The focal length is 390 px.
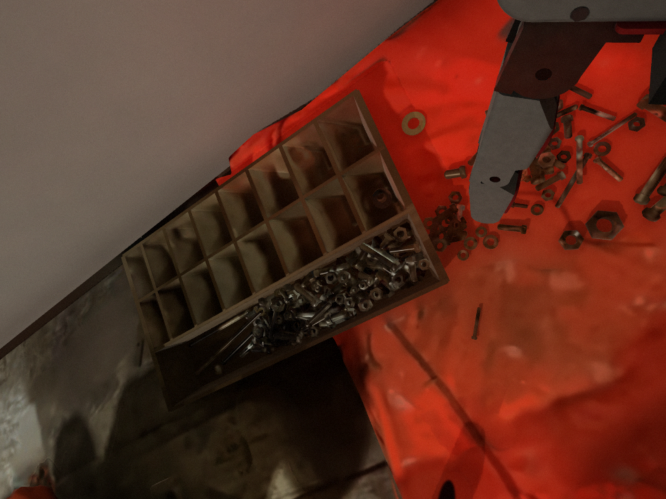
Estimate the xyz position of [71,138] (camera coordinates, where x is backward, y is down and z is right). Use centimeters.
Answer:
(-36.2, -10.4, -24.3)

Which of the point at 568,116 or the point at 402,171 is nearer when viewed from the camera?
the point at 568,116

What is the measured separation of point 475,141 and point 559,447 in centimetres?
27.0

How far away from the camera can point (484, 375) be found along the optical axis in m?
0.342

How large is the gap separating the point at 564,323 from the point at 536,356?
3.5cm

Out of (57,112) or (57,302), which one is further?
(57,302)

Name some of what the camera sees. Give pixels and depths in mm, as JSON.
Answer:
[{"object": "nut", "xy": [616, 229], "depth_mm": 301}, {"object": "bolt", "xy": [642, 195], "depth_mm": 296}]

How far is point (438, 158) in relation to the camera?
0.375 metres

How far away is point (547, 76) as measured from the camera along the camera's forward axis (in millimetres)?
154

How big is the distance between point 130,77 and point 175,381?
1.062 ft

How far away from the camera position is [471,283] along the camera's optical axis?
353 millimetres

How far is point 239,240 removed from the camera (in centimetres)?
41.3

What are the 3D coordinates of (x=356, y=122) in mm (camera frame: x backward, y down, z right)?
(-398, -130, 24)

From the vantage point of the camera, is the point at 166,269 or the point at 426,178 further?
the point at 166,269

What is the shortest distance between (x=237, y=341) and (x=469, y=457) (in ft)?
0.876

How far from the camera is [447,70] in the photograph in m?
0.377

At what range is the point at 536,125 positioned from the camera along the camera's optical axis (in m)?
0.177

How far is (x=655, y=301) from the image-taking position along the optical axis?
0.972ft
